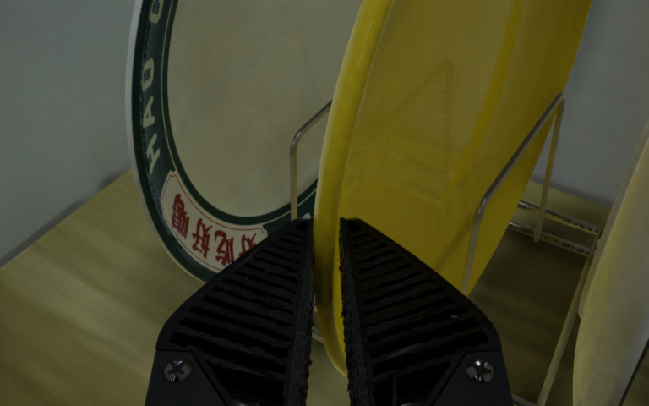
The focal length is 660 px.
Q: How far must I push the gripper forward so the fingertips line up with the wire plate rack @ (575, 306), in centimetres?
A: Close to 1.7 cm.
Q: Tell me the sideways offset of the wire plate rack @ (575, 306) relative to the end effector. Report lengths in centimetres.
A: Probably 7.9 cm to the right.
